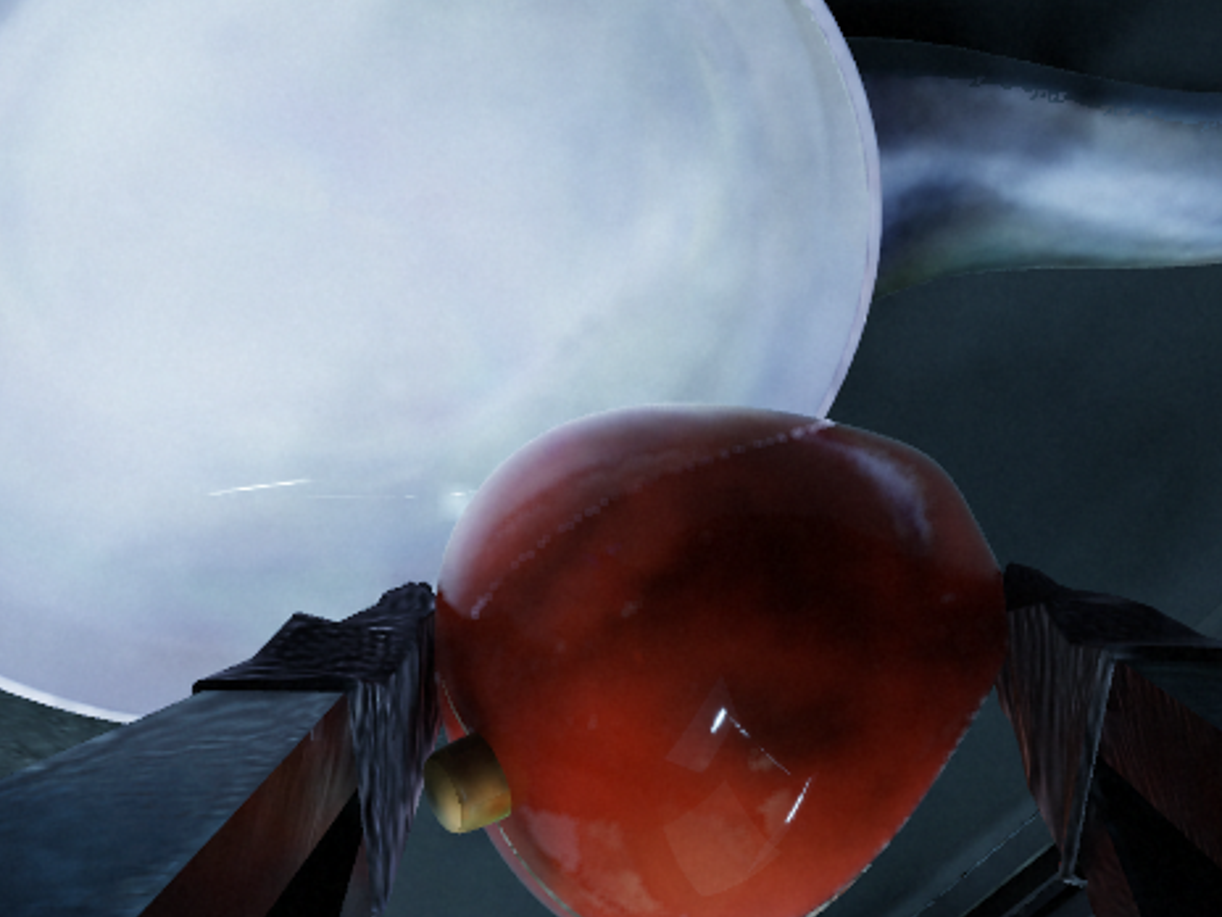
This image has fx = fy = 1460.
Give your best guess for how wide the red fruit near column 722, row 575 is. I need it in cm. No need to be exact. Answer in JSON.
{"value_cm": 5}
